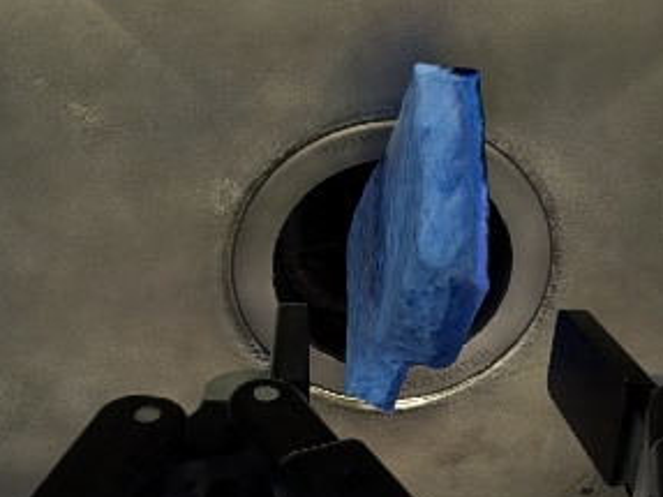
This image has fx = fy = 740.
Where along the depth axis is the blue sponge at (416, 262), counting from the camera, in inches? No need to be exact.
7 inches
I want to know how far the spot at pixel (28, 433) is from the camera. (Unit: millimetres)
291 millimetres
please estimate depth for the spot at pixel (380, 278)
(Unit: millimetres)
214 millimetres
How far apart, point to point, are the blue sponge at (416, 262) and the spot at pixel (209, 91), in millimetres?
102 millimetres
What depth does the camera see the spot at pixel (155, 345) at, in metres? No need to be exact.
0.28 metres
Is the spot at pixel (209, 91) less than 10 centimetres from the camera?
no
